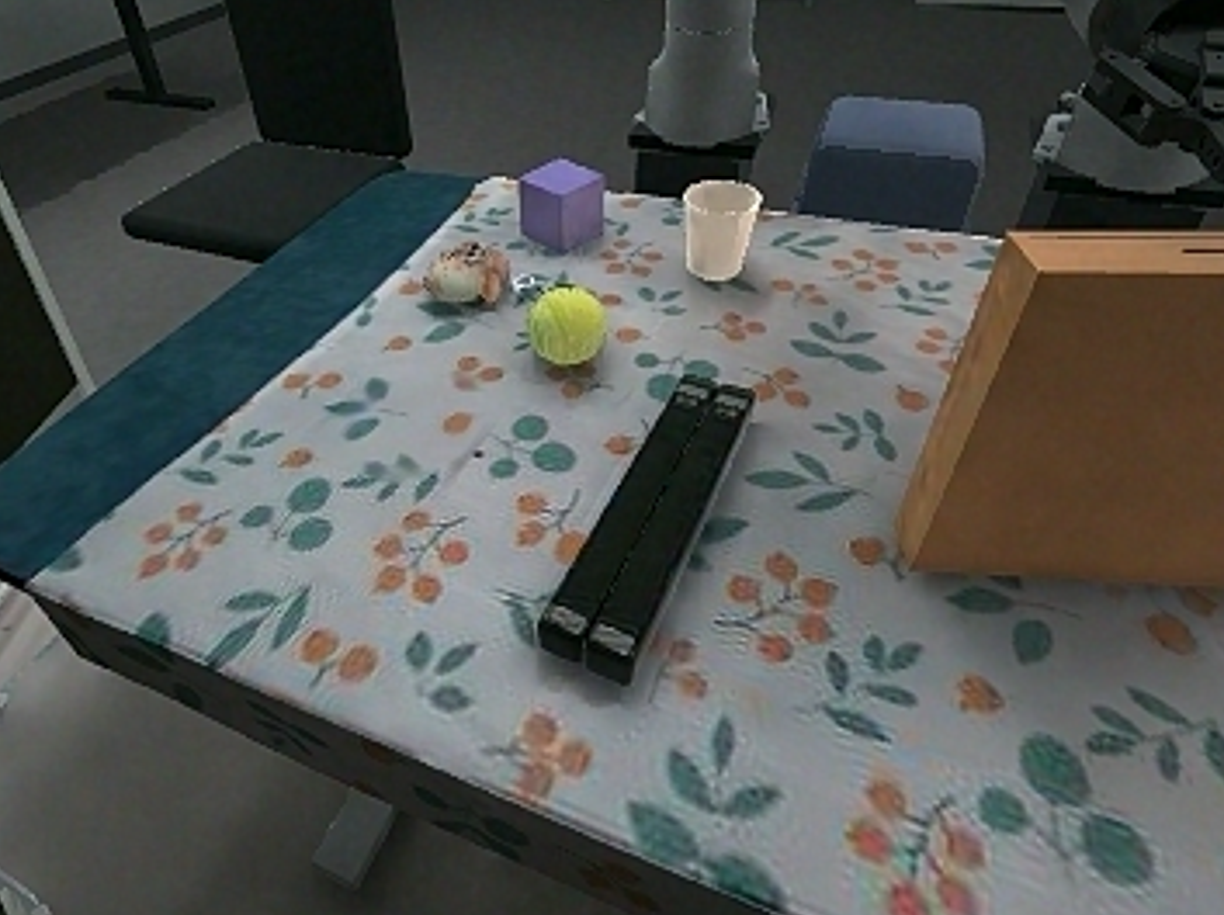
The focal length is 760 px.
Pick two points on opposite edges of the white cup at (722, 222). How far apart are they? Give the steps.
True size ≈ 10.5 cm
Opposite edges: (722, 180), (722, 280)
Size in pixels = 280 - 180 = 100 px
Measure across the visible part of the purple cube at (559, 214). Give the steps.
True size ≈ 10.9 cm
Opposite edges: (559, 159), (559, 253)
Size in pixels = 253 - 159 = 94 px
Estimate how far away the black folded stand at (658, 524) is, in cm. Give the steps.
True size ≈ 6.1 cm
Opposite edges: (610, 502), (696, 542)
Size in pixels = sqrt((696 - 610)^2 + (542 - 502)^2) = 95 px
Depth = focal length * true size / size in pixels = 760 * 6.1 / 95 = 48.8 cm
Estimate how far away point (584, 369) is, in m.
0.674
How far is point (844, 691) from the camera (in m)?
0.430
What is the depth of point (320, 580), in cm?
51.2
